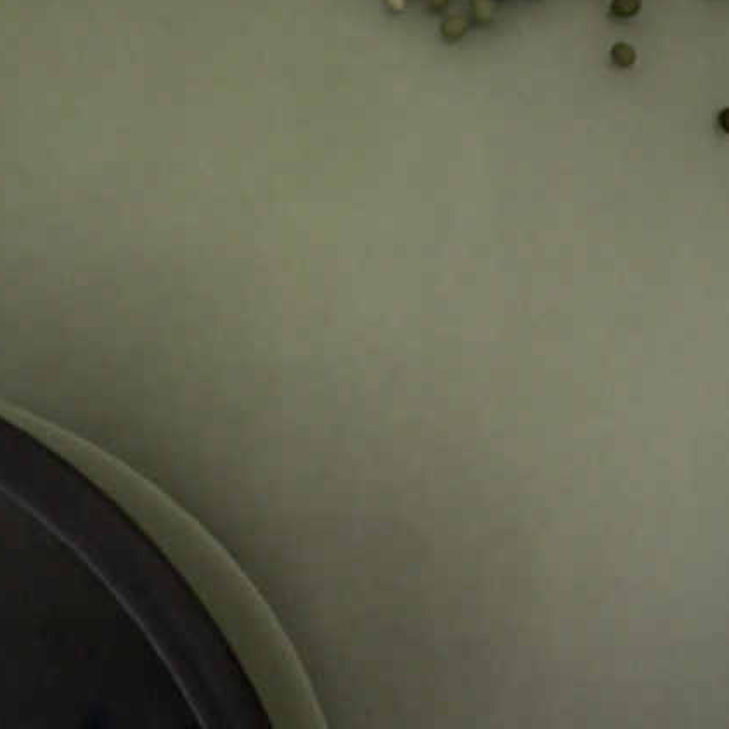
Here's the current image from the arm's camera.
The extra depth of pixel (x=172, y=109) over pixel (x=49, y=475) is 3.2 inches.
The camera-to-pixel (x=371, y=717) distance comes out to 6.5 inches.
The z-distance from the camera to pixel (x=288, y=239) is 6.8 inches.
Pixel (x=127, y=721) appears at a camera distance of 6.2 inches.
